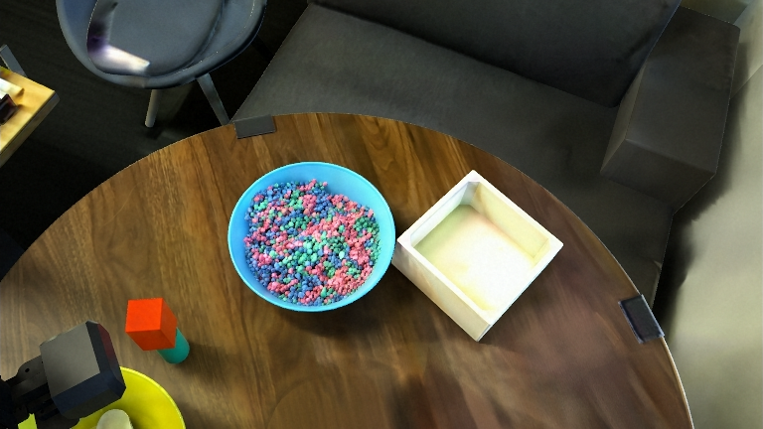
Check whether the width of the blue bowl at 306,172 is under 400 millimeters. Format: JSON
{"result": true}
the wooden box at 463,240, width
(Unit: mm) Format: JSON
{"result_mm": 132}
